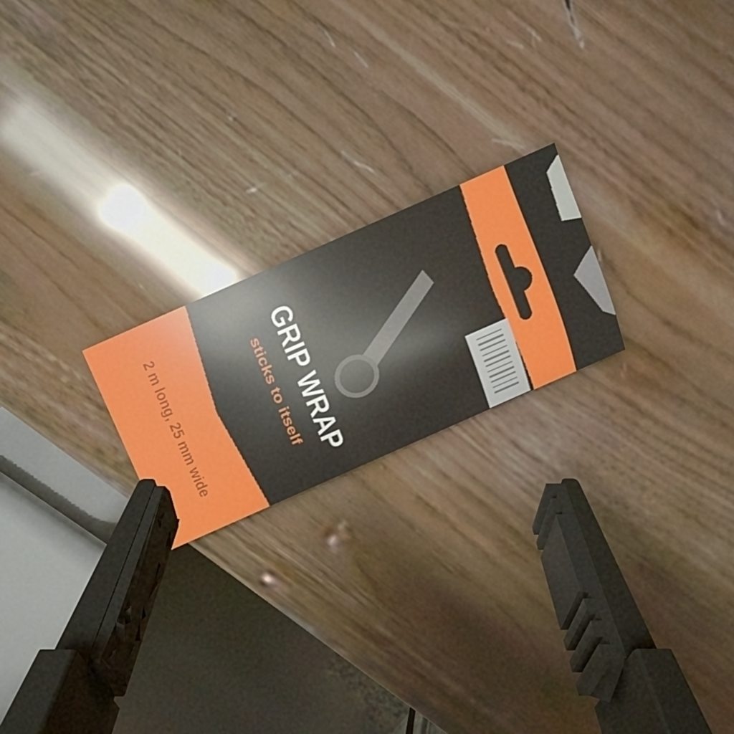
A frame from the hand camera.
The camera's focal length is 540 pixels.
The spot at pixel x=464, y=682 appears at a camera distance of 236 mm.
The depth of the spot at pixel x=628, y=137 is 222 mm.
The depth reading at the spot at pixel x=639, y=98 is 221 mm.
